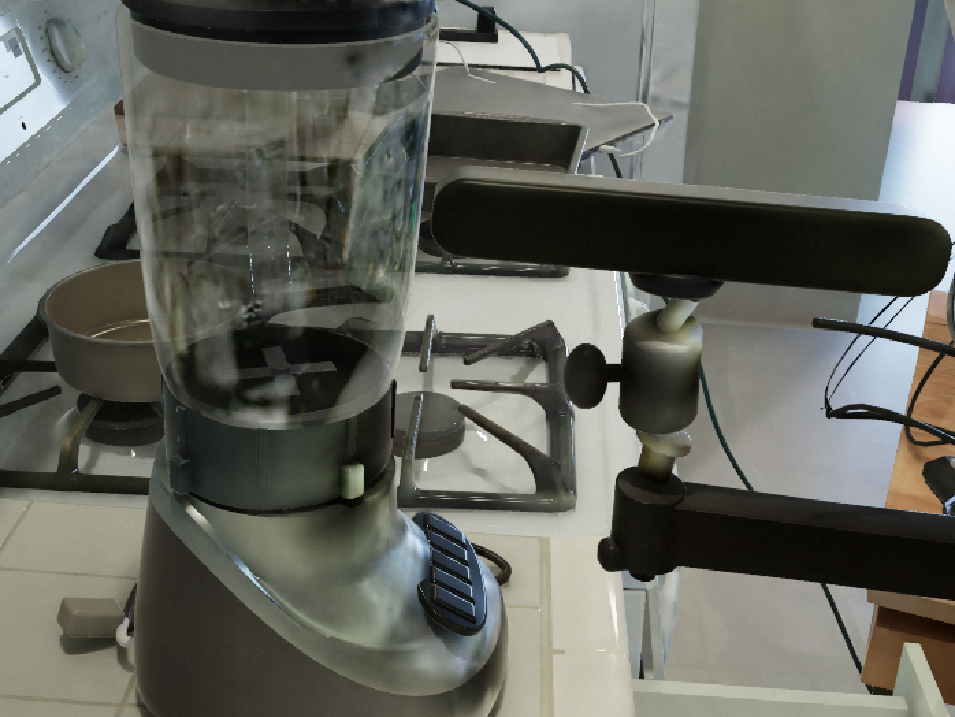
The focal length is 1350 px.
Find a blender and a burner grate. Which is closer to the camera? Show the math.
Blender: pixel (281, 626), depth ≈ 64.0 cm
Burner grate: pixel (561, 452), depth ≈ 98.4 cm
Compare the depths: 64.0 < 98.4
Closer to the camera: blender
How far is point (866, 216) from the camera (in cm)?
45.2
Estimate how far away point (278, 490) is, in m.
0.629
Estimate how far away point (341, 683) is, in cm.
64.6
